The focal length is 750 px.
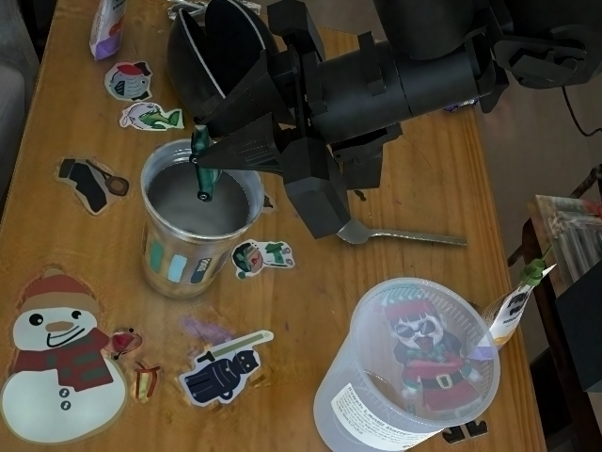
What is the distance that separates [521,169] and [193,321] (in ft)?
6.129

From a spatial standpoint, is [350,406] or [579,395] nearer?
[350,406]

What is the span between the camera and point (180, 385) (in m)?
0.622

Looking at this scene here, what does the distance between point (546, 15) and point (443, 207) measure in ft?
1.223

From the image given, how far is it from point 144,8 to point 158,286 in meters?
0.370

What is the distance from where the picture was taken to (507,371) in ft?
2.382

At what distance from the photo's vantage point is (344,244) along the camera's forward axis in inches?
29.75

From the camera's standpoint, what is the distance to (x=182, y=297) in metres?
0.663

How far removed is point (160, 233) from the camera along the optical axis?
58.4 cm

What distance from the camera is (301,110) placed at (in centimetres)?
51.4

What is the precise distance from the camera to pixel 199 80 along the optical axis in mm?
758

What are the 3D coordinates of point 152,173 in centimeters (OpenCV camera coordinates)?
(-11.8, -4.2, 60.3)

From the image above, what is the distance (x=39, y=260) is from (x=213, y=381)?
0.183 meters

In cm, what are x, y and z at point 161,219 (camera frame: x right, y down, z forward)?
(-10.3, -0.5, 55.8)

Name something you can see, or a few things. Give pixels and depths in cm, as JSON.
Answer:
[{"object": "clear plastic cup", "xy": [400, 337], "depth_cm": 63.4}, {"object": "fruit puree pouch", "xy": [109, 34], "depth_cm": 77.9}, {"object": "spoon", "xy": [359, 234], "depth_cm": 76.6}, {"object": "green toy car", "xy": [204, 142], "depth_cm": 54.2}]

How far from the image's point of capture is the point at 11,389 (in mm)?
580

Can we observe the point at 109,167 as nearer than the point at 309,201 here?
No

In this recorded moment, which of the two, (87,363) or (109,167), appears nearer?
(87,363)
